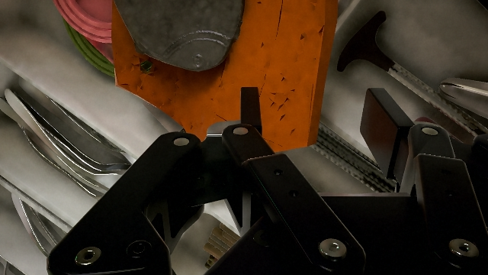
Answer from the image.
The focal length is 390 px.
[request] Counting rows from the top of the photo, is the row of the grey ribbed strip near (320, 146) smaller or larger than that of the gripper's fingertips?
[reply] larger
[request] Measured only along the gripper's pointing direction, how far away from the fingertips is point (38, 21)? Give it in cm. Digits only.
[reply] 17.7
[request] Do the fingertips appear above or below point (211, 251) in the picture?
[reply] above
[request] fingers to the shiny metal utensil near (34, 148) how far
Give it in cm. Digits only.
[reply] 31.1
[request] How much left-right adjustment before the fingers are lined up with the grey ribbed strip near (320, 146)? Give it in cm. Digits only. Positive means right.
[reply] 2.8
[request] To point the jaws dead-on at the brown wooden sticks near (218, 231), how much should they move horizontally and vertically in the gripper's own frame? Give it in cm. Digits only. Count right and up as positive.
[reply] -5.0, -18.2
